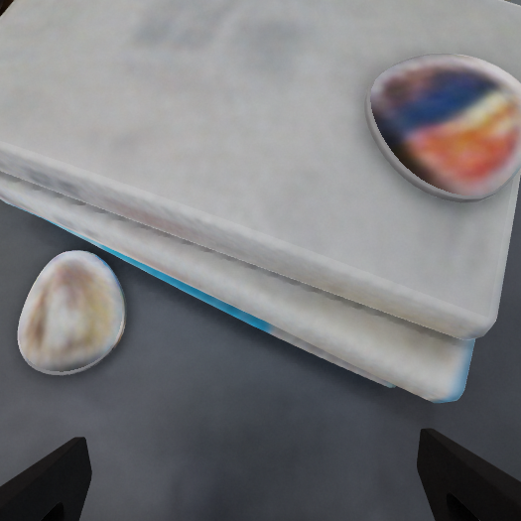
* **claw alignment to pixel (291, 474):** right 1in; down 3in
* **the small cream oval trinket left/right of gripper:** left
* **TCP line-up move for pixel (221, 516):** left 1in; down 3in
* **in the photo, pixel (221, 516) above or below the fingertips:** below
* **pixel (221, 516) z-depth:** 7in
